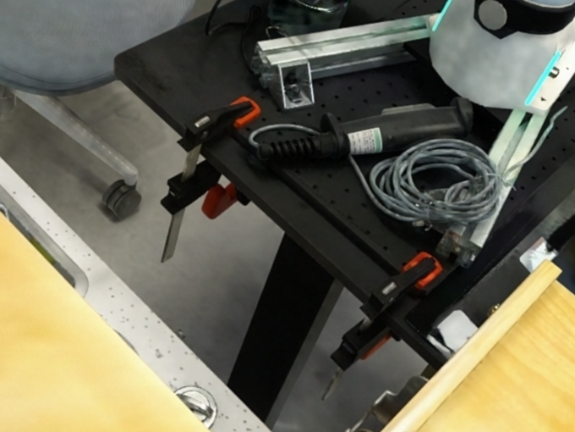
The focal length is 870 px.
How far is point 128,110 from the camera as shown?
6.238ft

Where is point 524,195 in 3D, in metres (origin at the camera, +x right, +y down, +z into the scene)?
(0.271, -0.024, 0.995)

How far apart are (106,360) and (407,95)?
2.208 feet

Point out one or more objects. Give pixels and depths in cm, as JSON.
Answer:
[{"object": "coiled gray cable", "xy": [471, 159], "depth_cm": 91.2}, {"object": "black handheld switch", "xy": [380, 133], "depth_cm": 95.3}]

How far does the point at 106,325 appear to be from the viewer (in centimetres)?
47.9

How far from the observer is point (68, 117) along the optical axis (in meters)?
1.656

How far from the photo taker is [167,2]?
4.770 ft

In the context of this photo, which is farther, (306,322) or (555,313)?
(306,322)

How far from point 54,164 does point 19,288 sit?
1.335 meters

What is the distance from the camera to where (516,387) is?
19.41 inches

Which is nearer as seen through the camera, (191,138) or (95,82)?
(191,138)

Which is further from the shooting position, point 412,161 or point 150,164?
point 150,164

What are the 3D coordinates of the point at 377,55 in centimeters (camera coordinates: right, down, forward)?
(11.1, -19.7, 106.6)

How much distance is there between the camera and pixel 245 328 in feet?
5.388

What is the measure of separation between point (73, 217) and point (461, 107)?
94.9cm

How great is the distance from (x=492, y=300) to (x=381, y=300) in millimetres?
150

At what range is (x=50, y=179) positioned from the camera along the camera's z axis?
5.725 feet

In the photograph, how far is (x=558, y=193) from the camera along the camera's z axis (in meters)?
1.028
